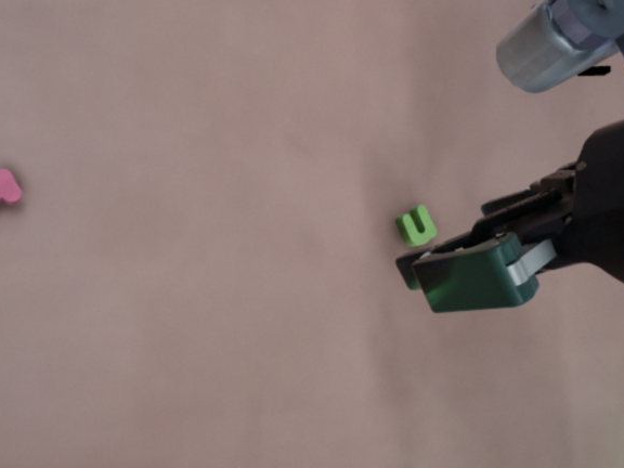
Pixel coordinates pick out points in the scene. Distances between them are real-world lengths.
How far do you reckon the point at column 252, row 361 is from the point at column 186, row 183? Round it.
~0.11 meters
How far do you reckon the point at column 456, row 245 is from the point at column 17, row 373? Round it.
~0.22 meters
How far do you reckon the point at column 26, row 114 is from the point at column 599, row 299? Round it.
~0.44 meters
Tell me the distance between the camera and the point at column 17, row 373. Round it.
~0.27 meters
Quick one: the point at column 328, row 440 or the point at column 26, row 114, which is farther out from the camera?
The point at column 328, row 440
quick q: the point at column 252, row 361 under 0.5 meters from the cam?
Yes
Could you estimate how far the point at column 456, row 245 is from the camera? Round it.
~0.29 meters
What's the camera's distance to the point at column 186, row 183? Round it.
~0.32 meters
